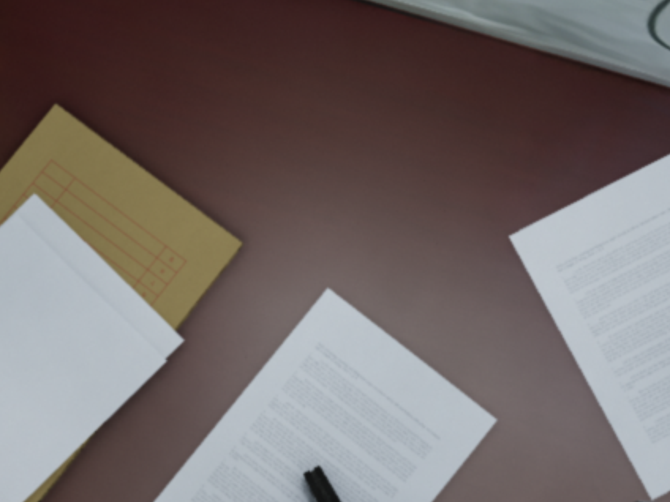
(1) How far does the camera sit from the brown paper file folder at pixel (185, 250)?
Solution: 238 centimeters
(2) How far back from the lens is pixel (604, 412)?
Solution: 237 centimeters
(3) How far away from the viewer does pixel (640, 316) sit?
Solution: 239 centimeters
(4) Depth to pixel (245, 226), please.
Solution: 240 centimeters
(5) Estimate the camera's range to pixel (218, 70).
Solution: 244 centimeters
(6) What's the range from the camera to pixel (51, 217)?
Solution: 239 centimeters
